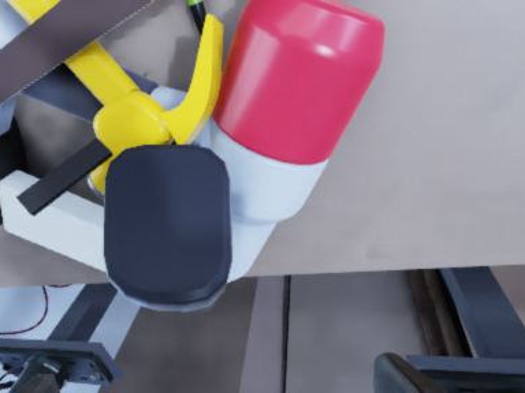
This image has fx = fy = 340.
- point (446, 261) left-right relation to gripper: right
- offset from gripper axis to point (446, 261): 0.193 meters right, then 0.078 meters down
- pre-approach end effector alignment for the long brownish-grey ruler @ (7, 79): 0.117 meters left, then 0.065 meters up
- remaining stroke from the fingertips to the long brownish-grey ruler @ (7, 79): 0.148 meters
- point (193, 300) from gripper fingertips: 0.048 meters
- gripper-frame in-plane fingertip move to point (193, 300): 0.008 meters left, then 0.013 meters down
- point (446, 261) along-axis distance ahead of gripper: 0.158 meters
